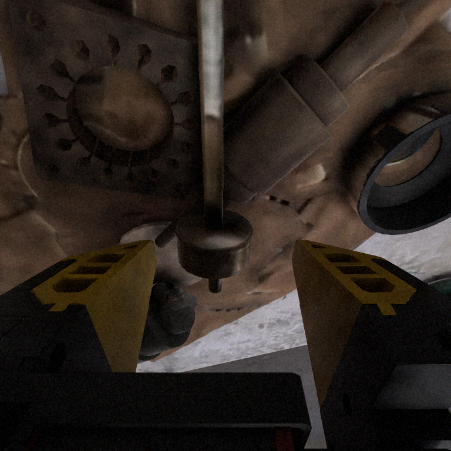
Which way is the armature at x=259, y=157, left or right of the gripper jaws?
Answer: right
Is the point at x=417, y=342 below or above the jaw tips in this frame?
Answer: below
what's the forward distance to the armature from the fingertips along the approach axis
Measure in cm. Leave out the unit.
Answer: 0.7
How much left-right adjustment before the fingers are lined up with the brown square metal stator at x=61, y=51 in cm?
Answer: left 5.5
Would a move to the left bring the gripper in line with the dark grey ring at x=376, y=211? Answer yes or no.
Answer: no
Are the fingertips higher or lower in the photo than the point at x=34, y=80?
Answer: lower
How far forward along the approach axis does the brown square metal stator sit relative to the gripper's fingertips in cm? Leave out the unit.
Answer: 0.8
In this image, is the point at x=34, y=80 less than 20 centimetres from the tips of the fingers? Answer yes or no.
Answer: yes
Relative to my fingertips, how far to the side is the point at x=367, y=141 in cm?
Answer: right 7.1
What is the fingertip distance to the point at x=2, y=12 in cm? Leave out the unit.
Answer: 12.0
